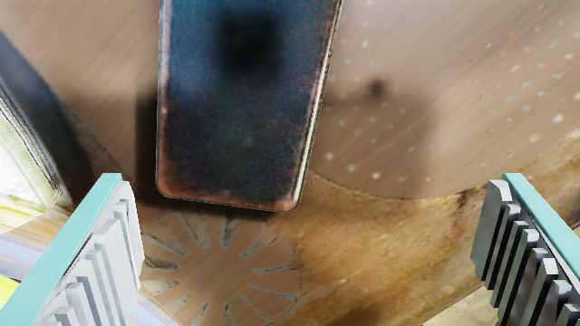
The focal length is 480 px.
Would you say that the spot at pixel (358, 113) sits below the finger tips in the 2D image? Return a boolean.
False

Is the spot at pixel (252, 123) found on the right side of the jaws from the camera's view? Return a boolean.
False

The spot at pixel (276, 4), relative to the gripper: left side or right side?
left

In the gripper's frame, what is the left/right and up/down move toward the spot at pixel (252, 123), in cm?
left: 2.2 and down: 2.8

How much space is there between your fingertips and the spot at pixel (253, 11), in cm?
11.2

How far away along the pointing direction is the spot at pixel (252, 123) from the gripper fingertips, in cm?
10.8

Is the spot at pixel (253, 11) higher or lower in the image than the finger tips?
Higher

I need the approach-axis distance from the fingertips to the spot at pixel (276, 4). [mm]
108

